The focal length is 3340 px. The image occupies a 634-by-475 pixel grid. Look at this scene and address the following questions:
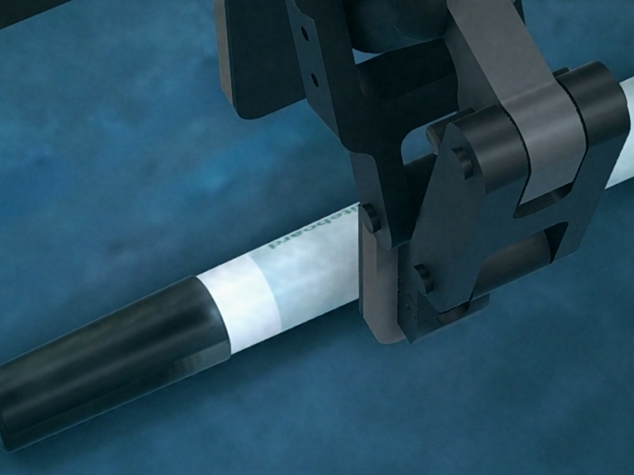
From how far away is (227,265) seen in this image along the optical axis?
0.59 metres

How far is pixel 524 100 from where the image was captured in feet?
1.58

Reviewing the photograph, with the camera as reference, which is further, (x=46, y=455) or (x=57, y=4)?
(x=46, y=455)

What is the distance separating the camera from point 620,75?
2.083 ft

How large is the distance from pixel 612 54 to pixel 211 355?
0.11 meters

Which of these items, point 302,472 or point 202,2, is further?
point 202,2

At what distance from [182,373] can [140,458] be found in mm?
17

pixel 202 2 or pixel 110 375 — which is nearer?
pixel 110 375

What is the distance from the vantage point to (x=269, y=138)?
0.63 metres

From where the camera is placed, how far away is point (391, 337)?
57.7 cm

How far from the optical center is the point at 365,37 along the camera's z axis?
0.51 meters

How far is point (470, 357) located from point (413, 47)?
87 millimetres

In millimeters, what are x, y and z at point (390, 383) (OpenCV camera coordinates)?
(13, 26, 597)

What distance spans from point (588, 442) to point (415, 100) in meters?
0.09

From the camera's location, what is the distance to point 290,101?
60.7 centimetres

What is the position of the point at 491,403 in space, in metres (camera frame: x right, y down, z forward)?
(0.031, 0.030, 0.595)

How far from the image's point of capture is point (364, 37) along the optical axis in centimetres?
50.9
